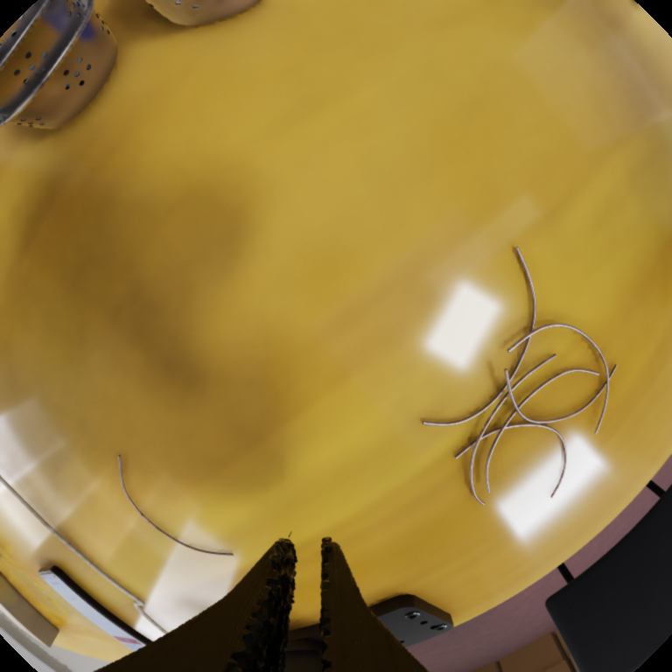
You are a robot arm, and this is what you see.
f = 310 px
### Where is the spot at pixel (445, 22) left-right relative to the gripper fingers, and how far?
5.6cm to the right

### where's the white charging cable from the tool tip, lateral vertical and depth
20.5cm to the left, then 10.0cm down, then 3.9cm forward

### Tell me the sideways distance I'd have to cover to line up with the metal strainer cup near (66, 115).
11.7cm to the left

